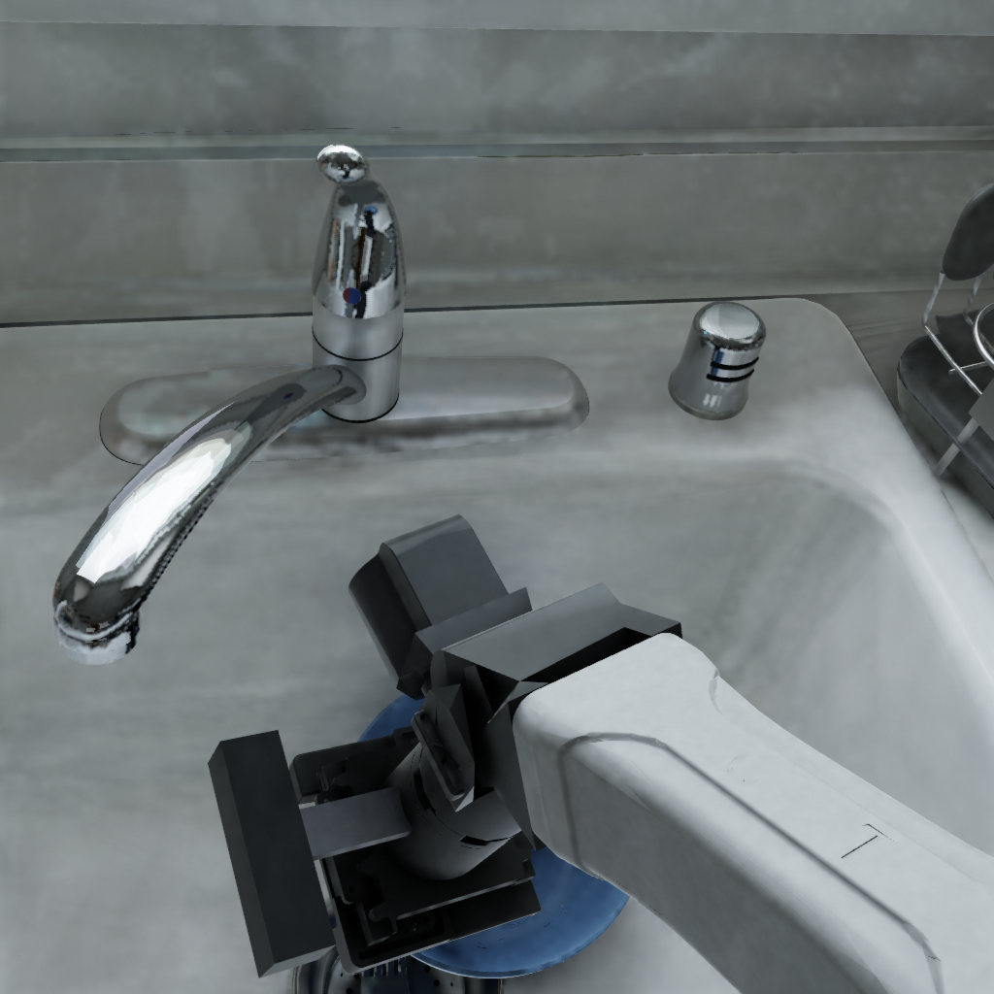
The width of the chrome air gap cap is 0.040 meters.
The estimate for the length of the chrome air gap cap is 0.066 meters.
